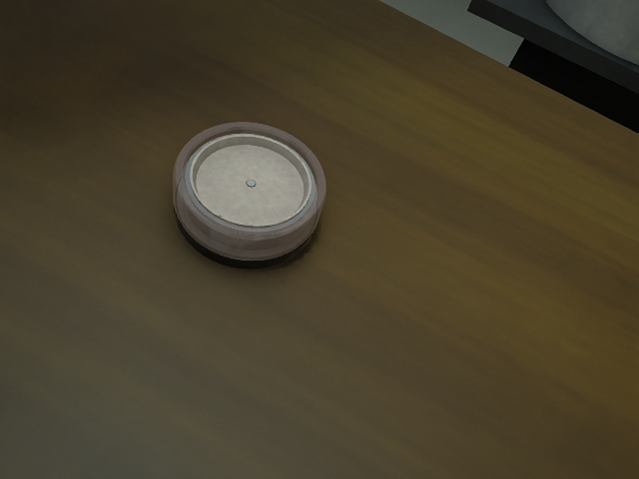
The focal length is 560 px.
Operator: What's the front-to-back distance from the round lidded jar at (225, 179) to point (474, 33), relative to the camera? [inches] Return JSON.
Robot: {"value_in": 61.2}
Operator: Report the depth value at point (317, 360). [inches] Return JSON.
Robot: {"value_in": 7.8}
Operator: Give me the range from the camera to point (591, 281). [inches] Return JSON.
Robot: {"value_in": 9.8}
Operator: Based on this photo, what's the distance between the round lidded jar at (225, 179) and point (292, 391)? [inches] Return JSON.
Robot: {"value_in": 3.3}
